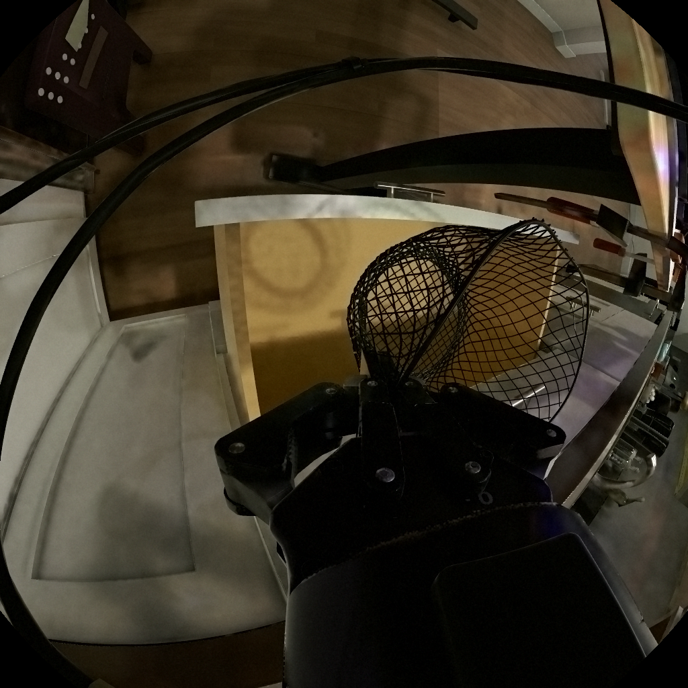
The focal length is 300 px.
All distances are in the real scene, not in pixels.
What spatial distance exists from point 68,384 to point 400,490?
1.845 feet

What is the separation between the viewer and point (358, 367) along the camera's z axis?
18.6 centimetres

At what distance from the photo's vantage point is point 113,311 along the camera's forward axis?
2.350 feet

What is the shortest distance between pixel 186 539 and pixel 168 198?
83.6 centimetres

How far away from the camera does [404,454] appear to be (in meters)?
0.089

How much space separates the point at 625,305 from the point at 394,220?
1.323m

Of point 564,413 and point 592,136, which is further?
point 564,413

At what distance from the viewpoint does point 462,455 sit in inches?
3.10

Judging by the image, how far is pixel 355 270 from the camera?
0.550 metres

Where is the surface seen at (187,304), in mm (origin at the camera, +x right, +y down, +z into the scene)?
(-479, -122, 825)

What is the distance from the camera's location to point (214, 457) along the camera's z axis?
271 mm

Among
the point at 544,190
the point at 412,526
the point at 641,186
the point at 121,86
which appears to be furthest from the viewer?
the point at 544,190

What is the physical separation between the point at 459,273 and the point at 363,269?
45.3 cm

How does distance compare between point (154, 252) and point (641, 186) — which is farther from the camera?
point (154, 252)

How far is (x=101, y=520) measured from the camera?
18.0 cm

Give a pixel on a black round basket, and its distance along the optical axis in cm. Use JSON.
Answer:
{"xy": [417, 247], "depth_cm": 22.2}

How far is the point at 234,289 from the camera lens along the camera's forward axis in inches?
9.30

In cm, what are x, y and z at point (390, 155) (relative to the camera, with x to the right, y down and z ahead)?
(8.7, -35.6, 48.5)
